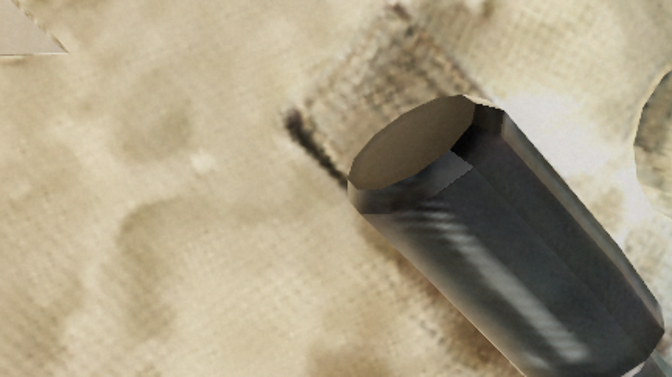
the spot at pixel column 357, row 165 camera depth: 24.0cm
the spot at pixel column 570, row 236 depth from viewpoint: 23.3cm
camera depth of the spot at pixel column 626, row 290: 24.1cm
distance from camera to the spot at pixel column 488, row 315: 24.3cm
range to the spot at pixel column 486, row 236: 22.8cm
